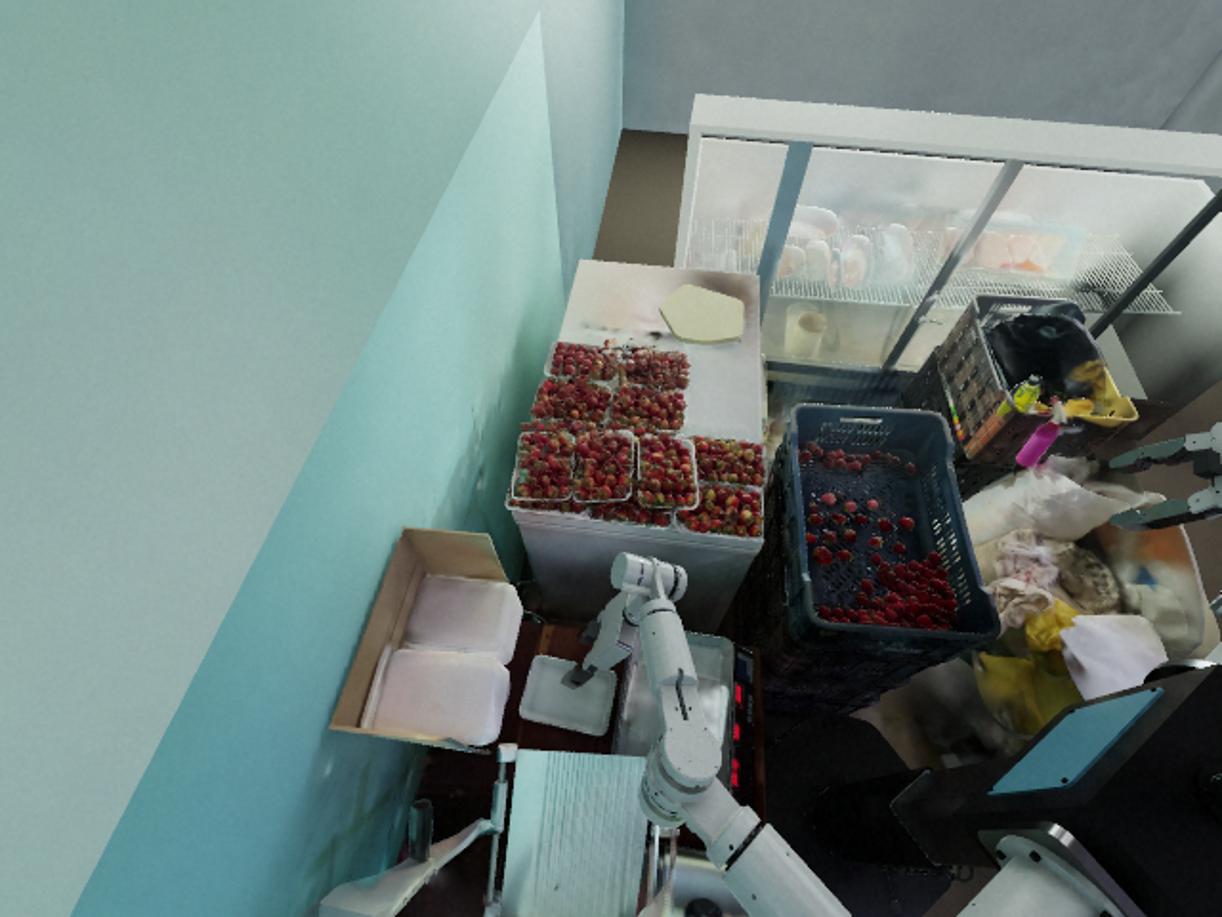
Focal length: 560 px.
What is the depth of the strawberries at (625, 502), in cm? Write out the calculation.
Real size ≈ 21.3 cm
Edges: (590, 499), (677, 508)
Size in pixels = √((677 - 590)² + (508 - 499)²) = 87 px
Distance = focal length · real size / size in pixels = 560 · 21.3 / 87 = 137.1 cm
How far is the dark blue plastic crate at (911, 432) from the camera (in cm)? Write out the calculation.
Real size ≈ 62.2 cm
Edges: (879, 406), (897, 657)
Size in pixels = √((897 - 879)² + (657 - 406)²) = 252 px
Distance = focal length · real size / size in pixels = 560 · 62.2 / 252 = 138.2 cm
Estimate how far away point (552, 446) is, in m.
1.43
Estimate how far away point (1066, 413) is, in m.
1.74
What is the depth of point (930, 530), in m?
1.45
